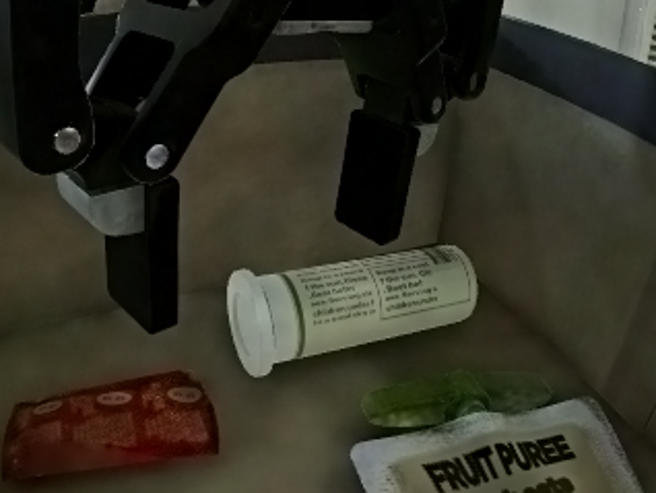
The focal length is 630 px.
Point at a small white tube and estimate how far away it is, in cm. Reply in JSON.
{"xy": [335, 296], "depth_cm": 20.6}
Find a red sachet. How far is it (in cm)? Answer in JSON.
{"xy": [182, 415], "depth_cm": 19.6}
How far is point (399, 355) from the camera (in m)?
0.23
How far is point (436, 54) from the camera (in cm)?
14.9
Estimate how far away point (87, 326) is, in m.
0.24
